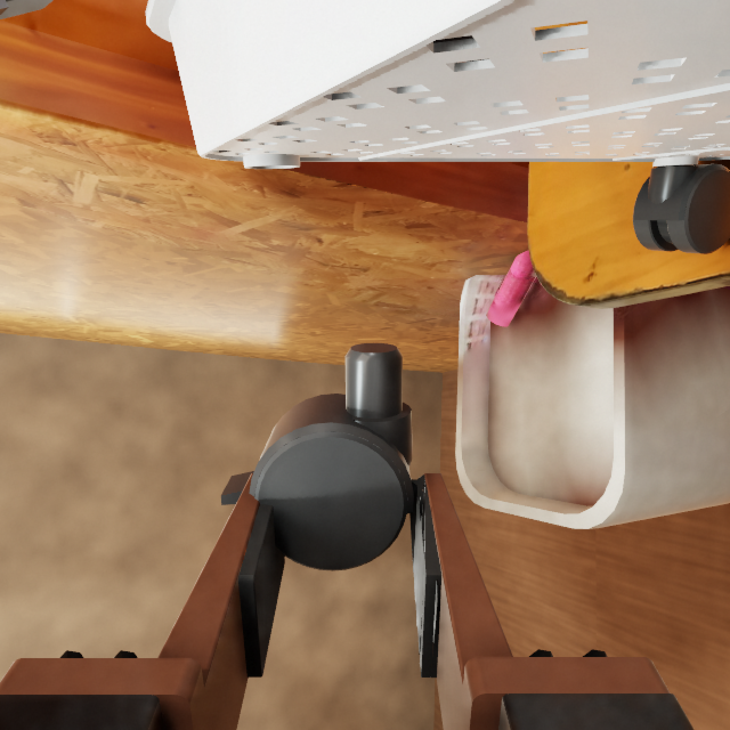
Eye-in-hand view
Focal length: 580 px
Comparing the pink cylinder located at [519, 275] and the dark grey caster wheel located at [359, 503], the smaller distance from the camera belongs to the dark grey caster wheel.
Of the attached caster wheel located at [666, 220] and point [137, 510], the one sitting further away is point [137, 510].
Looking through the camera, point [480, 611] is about 9.9 centimetres away.
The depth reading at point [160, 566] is 123.3 centimetres.
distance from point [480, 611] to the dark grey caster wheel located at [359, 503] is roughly 3.8 centimetres
